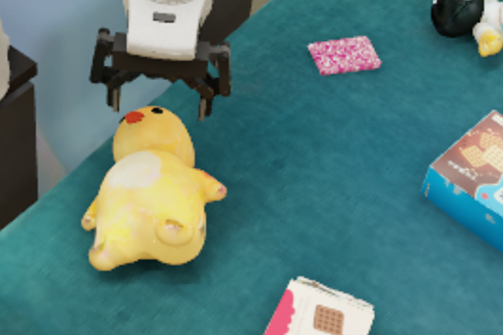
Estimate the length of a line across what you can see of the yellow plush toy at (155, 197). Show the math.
Real span ≈ 12.1 cm
Edges: (104, 178), (205, 217)
Span in the image = √((205 − 104)² + (217 − 178)²) = 108 px
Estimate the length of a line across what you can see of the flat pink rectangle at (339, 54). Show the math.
Real span ≈ 8.6 cm
Edges: (315, 58), (374, 50)
Span in the image = √((374 − 315)² + (58 − 50)²) = 60 px
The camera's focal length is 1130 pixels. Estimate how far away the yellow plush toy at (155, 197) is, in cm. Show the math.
Distance = focal length × real span ÷ span in the image = 1130 × 12.1 ÷ 108 = 126.6 cm
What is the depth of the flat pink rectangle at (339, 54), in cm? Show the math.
Distance = focal length × real span ÷ span in the image = 1130 × 8.6 ÷ 60 = 162.0 cm
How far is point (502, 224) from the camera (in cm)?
134.4
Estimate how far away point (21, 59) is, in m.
1.432
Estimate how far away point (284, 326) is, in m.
1.199
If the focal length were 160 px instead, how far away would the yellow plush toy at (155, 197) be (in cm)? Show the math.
Distance = focal length × real span ÷ span in the image = 160 × 12.1 ÷ 108 = 17.9 cm
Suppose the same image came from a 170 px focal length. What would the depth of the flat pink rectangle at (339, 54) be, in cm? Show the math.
Distance = focal length × real span ÷ span in the image = 170 × 8.6 ÷ 60 = 24.4 cm
